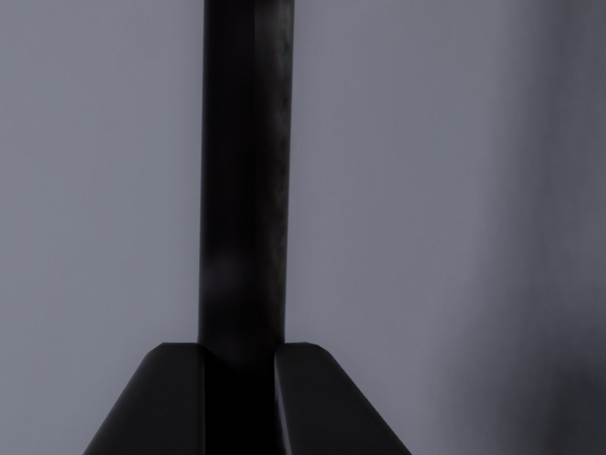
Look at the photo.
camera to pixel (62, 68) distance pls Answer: I'd estimate 11.8 cm.
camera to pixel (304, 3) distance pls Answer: I'd estimate 11.7 cm.
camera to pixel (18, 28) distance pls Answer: I'd estimate 11.6 cm.
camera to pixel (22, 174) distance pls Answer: I'd estimate 12.2 cm.
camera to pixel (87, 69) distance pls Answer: I'd estimate 11.8 cm.
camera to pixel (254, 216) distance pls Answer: I'd estimate 7.5 cm.
